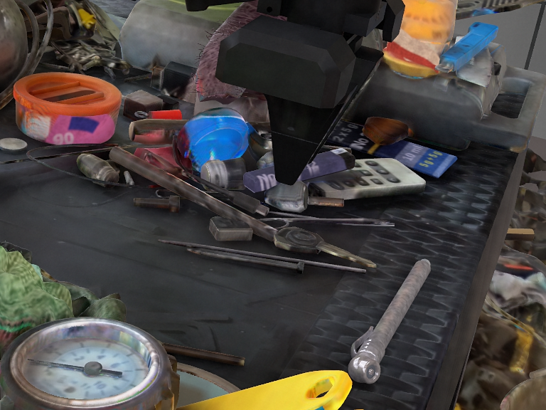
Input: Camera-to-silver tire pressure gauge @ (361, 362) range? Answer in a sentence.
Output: The silver tire pressure gauge @ (361, 362) appears at a camera distance of 51.1cm.
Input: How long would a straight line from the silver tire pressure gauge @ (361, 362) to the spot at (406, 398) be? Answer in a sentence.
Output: Measured point to point, the silver tire pressure gauge @ (361, 362) and the spot at (406, 398) are 2.7cm apart.
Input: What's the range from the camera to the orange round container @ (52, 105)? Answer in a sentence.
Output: The camera depth at the orange round container @ (52, 105) is 70.5cm.
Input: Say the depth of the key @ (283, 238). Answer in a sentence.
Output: The key @ (283, 238) appears at a camera distance of 63.9cm.
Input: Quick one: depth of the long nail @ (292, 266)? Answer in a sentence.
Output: Measured from the camera, the long nail @ (292, 266) is 61.2cm away.
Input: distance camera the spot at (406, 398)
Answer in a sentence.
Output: From where the picture was taken, the spot at (406, 398) is about 51.1cm away.
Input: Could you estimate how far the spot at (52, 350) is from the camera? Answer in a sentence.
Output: Along the camera's viewing axis, the spot at (52, 350) is 37.6cm out.
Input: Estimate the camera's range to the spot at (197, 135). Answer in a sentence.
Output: The distance between the lens and the spot at (197, 135) is 69.4cm.
